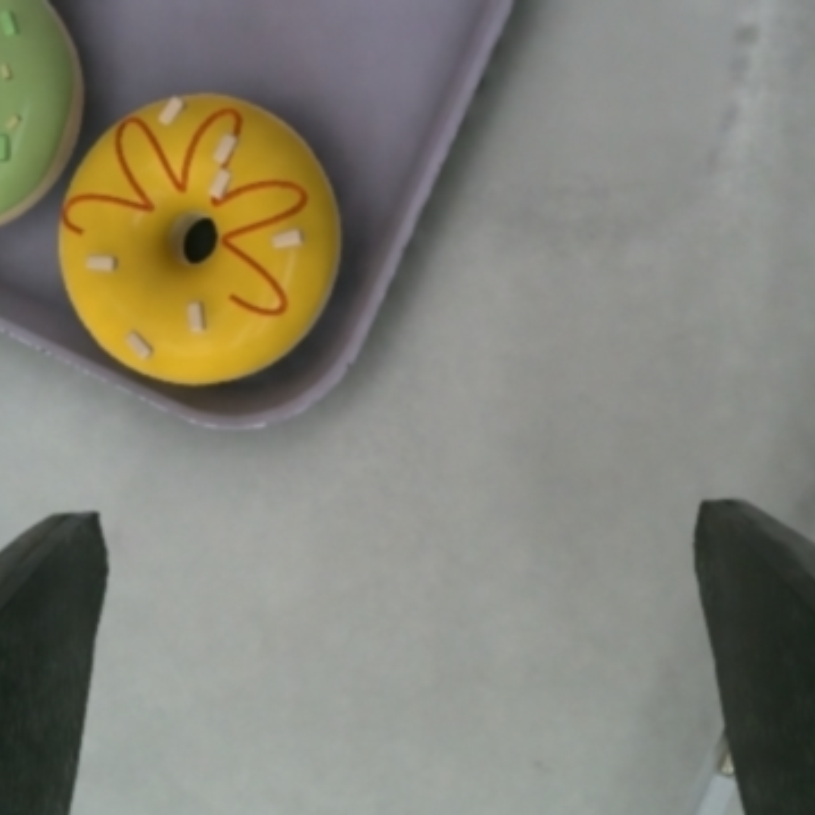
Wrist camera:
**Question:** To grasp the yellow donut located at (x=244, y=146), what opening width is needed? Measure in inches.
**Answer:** About 2.6in

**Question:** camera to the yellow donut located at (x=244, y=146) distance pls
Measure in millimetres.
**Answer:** About 248mm

